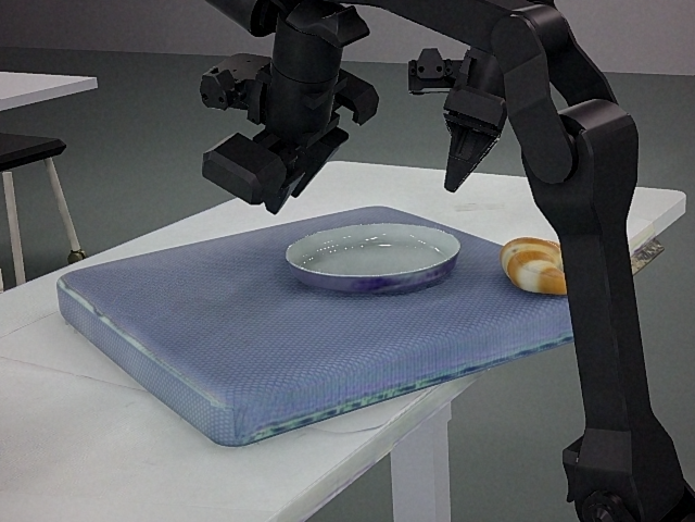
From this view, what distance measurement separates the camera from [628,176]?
2.803ft

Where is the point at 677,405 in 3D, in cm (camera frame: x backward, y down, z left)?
(-288.3, 34.2, -78.4)

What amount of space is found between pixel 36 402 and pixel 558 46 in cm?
58.0

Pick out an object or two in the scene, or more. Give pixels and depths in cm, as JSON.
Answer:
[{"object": "plate", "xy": [361, 270], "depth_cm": 124.4}]

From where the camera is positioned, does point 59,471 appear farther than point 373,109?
No

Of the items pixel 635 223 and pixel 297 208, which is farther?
pixel 297 208

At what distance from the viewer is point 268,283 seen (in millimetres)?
1229

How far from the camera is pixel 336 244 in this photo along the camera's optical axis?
1.322m

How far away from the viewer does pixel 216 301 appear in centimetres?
118.6

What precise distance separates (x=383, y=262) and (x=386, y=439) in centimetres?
28.4

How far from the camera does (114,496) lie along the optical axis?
933 mm

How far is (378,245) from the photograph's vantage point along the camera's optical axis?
4.344 ft

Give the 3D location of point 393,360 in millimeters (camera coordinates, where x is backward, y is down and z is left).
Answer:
(-1062, 87, -40)

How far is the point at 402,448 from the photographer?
1958mm

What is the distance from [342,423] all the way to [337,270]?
25.1cm

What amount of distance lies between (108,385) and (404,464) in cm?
90.8

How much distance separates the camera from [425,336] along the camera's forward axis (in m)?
1.087

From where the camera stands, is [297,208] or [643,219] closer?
[643,219]
